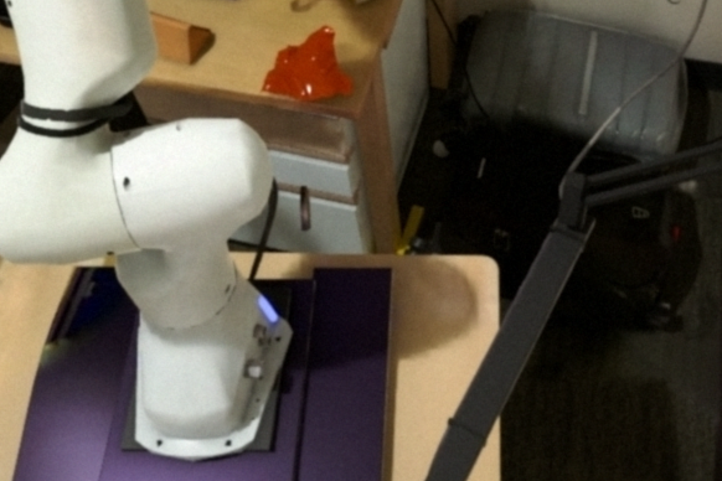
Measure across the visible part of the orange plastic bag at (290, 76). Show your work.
True size ≈ 12.6 cm
Opposite edges: (261, 87), (336, 60)
Size in pixels = √((336 − 261)² + (87 − 60)²) = 80 px
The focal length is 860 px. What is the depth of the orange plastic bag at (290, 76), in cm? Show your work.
Depth = focal length × true size / size in pixels = 860 × 12.6 / 80 = 135.4 cm
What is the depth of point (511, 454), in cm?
180.0
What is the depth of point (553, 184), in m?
1.888
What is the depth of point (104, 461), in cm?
99.3
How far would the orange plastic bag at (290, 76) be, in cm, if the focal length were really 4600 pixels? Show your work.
Depth = focal length × true size / size in pixels = 4600 × 12.6 / 80 = 724.5 cm
